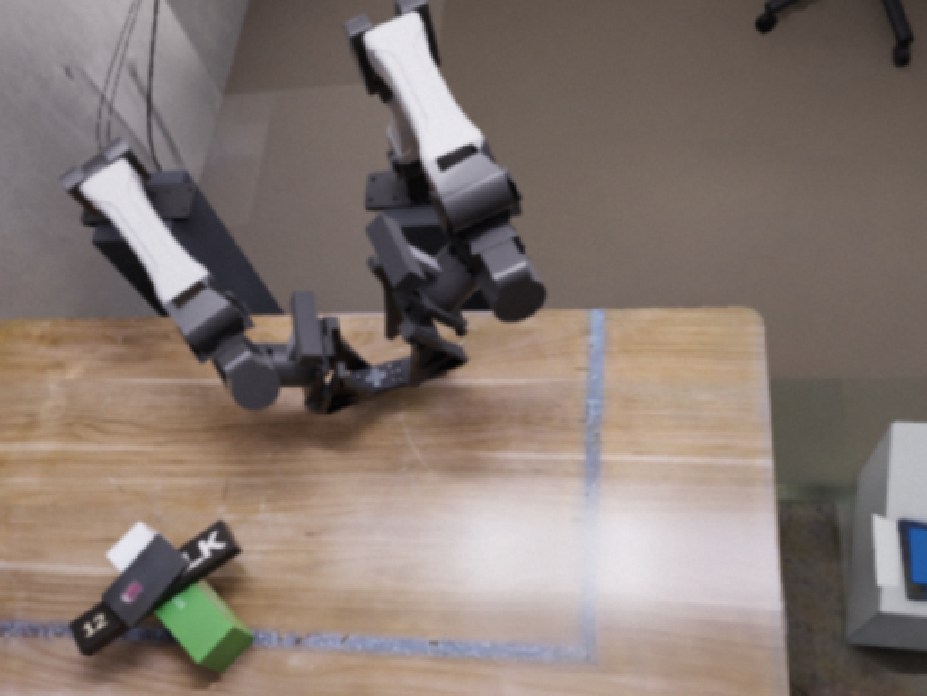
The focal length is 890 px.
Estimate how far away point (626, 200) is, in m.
2.358
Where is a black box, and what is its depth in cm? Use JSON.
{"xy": [205, 553], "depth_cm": 109.0}
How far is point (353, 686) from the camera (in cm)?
107.6
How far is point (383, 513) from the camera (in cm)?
116.8
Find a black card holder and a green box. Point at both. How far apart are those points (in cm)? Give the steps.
Black card holder: at (148, 574), depth ≈ 108.2 cm
Green box: at (220, 630), depth ≈ 106.2 cm
Gap across the image ≈ 11.1 cm
Depth gap = 108.2 - 106.2 = 2.0 cm
Distance = sqrt(gap across the image^2 + depth gap^2) = sqrt(11.1^2 + 2.0^2) = 11.3 cm
